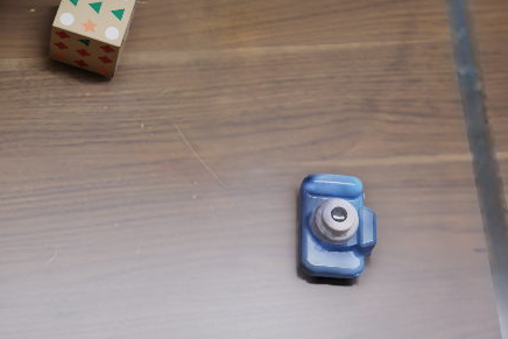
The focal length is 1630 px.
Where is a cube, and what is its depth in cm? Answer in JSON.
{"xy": [91, 6], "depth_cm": 130.4}
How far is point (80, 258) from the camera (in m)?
1.289
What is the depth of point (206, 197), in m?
1.319
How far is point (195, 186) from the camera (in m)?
1.321
